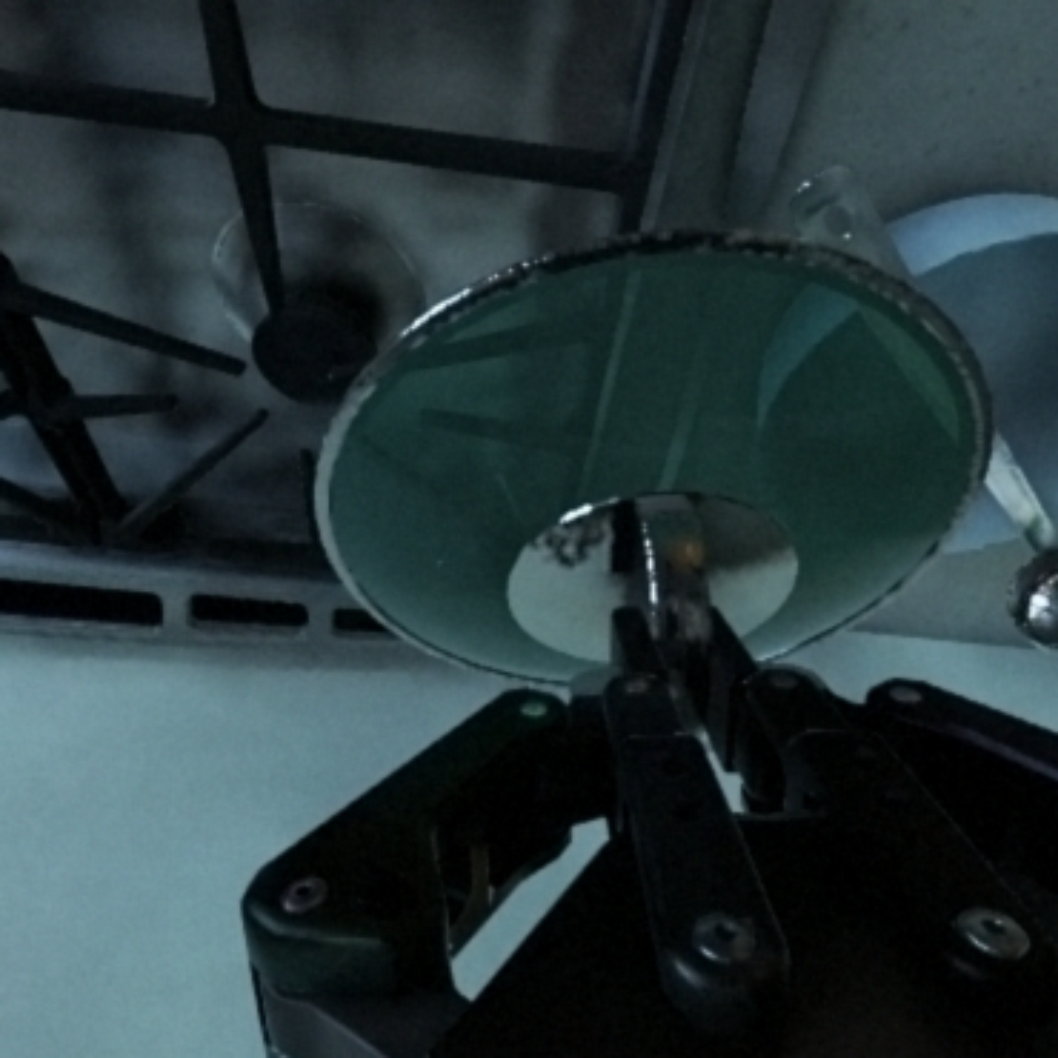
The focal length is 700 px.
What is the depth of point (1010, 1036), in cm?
6.2
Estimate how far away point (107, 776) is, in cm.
42.5
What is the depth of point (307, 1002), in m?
0.07
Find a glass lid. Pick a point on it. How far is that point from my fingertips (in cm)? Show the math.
Where the fingertips would meet: pixel (664, 648), depth ≈ 16.8 cm
Glass lid: pixel (556, 401), depth ≈ 14.2 cm
Forward = object depth - fingertip depth = 14.2 - 16.8 = -2.6 cm
Right of the fingertips ≈ -2.6 cm
Down from the fingertips ≈ -5.4 cm
Distance = √(forward² + right² + down²) = √((-2.6)² + (-2.6)² + (-5.4)²) = 6.5 cm
